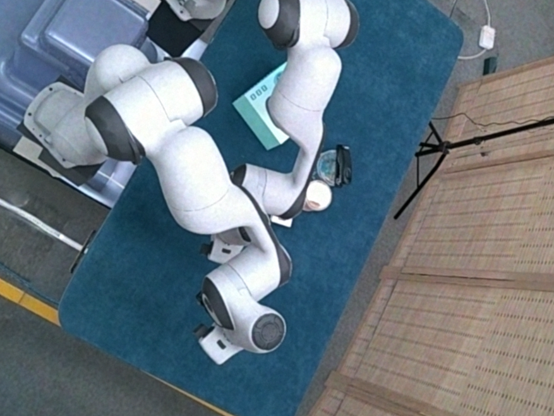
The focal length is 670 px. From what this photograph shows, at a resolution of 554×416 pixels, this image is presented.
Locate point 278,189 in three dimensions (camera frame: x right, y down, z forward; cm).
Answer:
(0.4, -4.0, 146.8)

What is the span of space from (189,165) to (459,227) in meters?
1.716

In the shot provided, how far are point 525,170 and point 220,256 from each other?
1.310 metres

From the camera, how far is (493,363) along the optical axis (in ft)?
6.603

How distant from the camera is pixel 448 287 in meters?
2.394

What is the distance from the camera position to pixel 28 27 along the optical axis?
1.699 m

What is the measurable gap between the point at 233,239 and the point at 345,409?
1.277 meters

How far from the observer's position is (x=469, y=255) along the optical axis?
7.827ft

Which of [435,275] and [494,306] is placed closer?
[494,306]

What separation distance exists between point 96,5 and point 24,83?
425mm

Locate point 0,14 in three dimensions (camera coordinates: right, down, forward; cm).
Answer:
(-80.6, -56.5, 196.2)

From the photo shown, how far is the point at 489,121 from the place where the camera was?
268.6 cm

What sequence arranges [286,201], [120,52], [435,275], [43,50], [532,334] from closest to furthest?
[120,52] → [286,201] → [43,50] → [532,334] → [435,275]

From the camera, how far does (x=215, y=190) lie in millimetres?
1067

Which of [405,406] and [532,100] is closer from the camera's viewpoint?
[405,406]

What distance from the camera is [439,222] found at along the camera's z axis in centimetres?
266.0

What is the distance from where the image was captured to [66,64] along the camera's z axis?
1.723 metres
